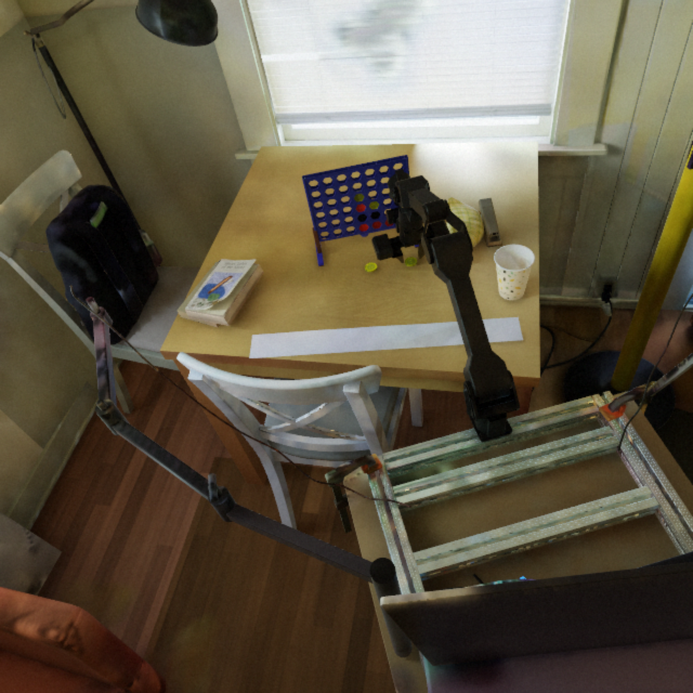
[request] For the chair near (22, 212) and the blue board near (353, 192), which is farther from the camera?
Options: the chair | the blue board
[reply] the chair
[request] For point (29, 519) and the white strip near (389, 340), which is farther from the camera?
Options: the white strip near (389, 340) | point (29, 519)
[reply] point (29, 519)
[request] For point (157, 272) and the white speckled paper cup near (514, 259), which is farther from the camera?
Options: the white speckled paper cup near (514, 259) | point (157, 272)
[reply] point (157, 272)
